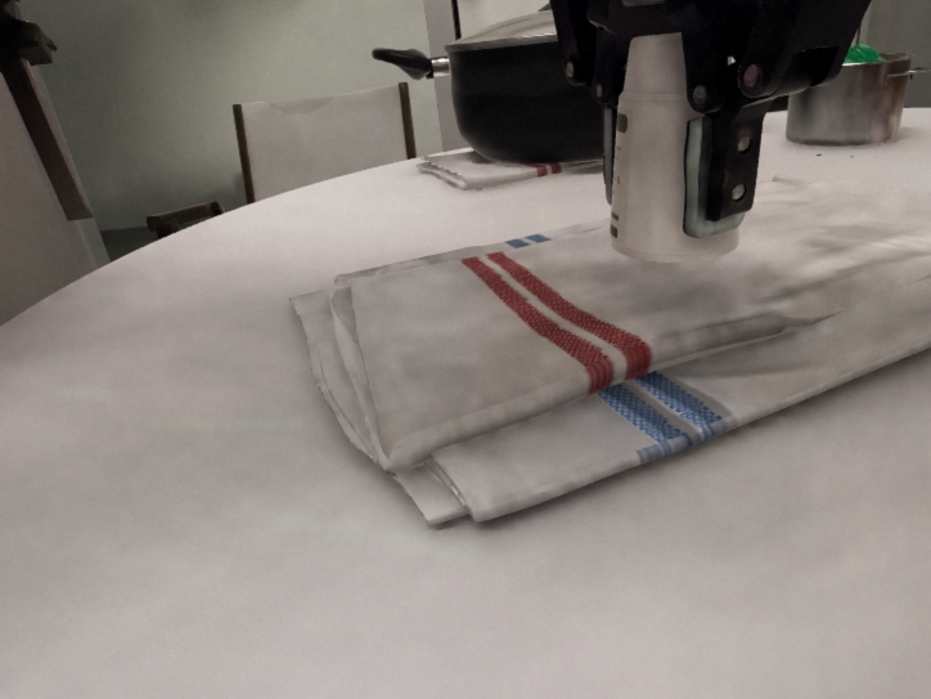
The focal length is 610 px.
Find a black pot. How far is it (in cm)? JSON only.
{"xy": [538, 120], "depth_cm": 51.5}
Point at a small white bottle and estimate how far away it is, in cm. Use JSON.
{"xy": [637, 223], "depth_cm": 20.4}
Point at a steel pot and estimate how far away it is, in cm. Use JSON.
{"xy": [877, 86], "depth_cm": 49.4}
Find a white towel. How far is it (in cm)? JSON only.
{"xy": [666, 410], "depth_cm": 18.6}
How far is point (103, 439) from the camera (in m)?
0.22
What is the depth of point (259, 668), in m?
0.13
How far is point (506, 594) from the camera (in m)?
0.14
